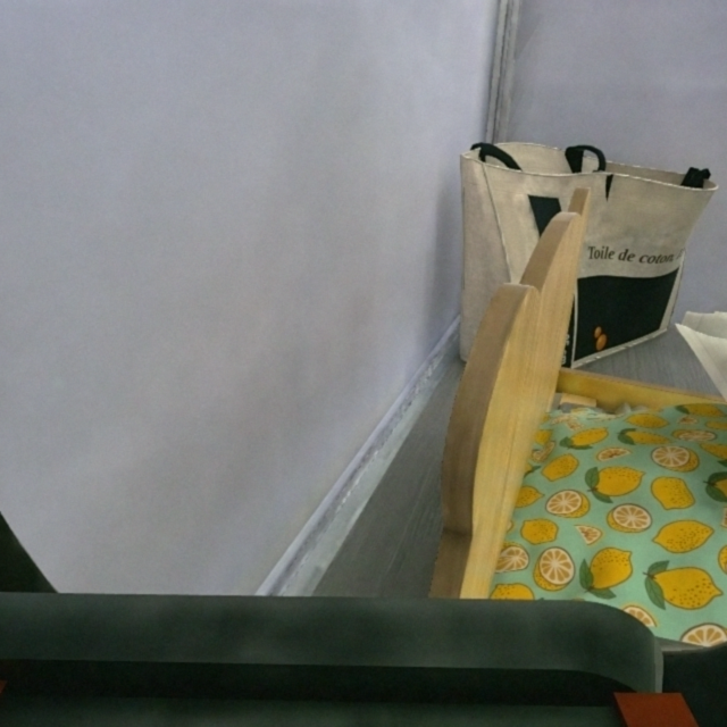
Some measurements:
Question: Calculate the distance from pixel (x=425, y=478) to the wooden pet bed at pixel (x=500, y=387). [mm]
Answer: Straight-line distance, pixel (x=425, y=478) to the wooden pet bed at pixel (x=500, y=387): 371 mm.

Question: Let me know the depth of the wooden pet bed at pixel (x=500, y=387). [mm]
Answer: Looking through the camera, the wooden pet bed at pixel (x=500, y=387) is about 168 mm away.

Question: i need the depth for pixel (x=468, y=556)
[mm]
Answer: The depth of pixel (x=468, y=556) is 175 mm.

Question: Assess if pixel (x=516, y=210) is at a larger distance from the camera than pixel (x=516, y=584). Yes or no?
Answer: yes

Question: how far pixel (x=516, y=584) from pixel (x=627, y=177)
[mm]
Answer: The 3D distance between pixel (x=516, y=584) and pixel (x=627, y=177) comes to 554 mm.

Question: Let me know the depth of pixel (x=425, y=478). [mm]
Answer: The camera is separated from pixel (x=425, y=478) by 524 mm.

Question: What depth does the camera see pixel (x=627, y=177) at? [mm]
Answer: The distance from the camera to pixel (x=627, y=177) is 656 mm.

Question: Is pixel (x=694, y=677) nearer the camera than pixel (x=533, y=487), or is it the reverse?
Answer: Between pixel (x=694, y=677) and pixel (x=533, y=487), the one more in the foreground is pixel (x=694, y=677).

